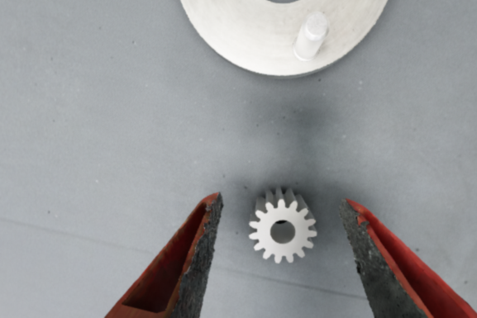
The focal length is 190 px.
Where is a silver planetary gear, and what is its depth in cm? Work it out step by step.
Position in the image: (264, 238)
Edge pixels: (249, 225), (313, 225)
Apparent span = 313 - 249 = 64 px
Real span ≈ 3.9 cm
Depth = focal length × real span / apparent span = 190 × 3.9 / 64 = 11.6 cm
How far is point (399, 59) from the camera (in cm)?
12.6
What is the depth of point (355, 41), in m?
0.117
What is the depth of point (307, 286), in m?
0.146
